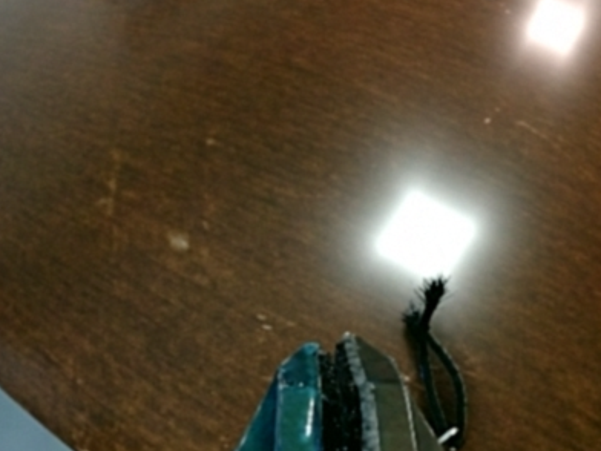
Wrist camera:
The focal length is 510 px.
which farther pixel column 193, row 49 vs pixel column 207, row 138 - pixel column 193, row 49
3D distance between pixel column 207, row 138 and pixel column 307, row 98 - 0.07 metres
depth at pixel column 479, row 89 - 0.34 metres
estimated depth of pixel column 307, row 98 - 0.34 metres
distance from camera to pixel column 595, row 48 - 0.36 metres
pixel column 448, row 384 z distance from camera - 0.24 metres
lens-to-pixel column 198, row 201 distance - 0.30 metres
